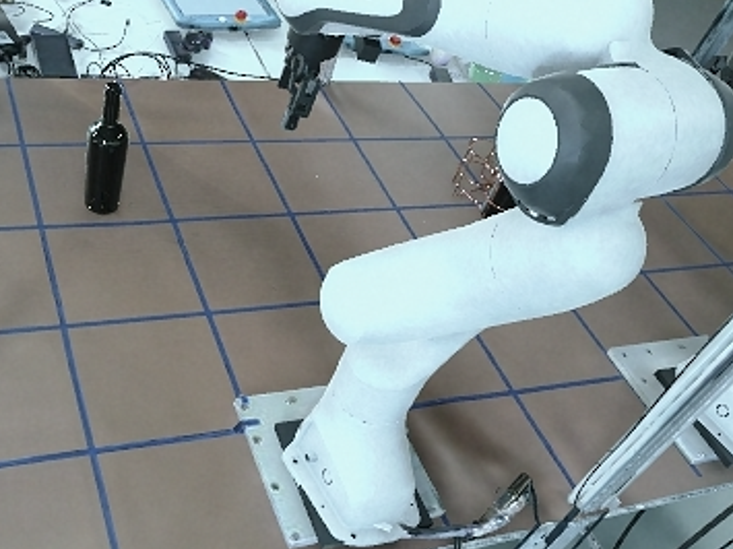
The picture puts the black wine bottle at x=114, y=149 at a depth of 1.4 metres.
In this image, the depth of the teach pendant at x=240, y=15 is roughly 2.2 metres.
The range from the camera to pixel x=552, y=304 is 0.8 metres.
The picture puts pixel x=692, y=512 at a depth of 2.4 metres.
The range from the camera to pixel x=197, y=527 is 1.1 metres.
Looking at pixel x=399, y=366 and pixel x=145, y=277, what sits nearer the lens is pixel x=399, y=366.
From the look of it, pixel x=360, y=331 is 0.9 metres from the camera.
